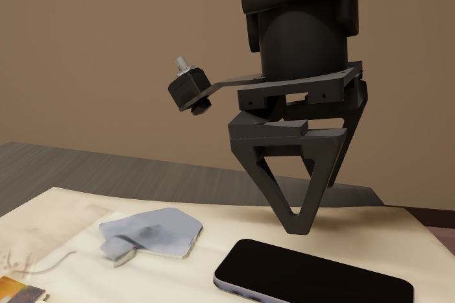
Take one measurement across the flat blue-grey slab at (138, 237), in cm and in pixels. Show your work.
True span ≈ 10.2 cm
Edges: (104, 241), (201, 230)
Span in pixels = √((201 - 104)² + (241 - 230)²) = 98 px
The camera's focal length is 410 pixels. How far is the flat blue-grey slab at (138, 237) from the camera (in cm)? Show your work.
Distance = focal length · true span / span in pixels = 410 · 10.2 / 98 = 42.7 cm
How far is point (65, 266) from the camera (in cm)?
37.9
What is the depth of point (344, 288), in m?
0.33
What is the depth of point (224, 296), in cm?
34.0
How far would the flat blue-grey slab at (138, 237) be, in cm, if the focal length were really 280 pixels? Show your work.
Distance = focal length · true span / span in pixels = 280 · 10.2 / 98 = 29.1 cm
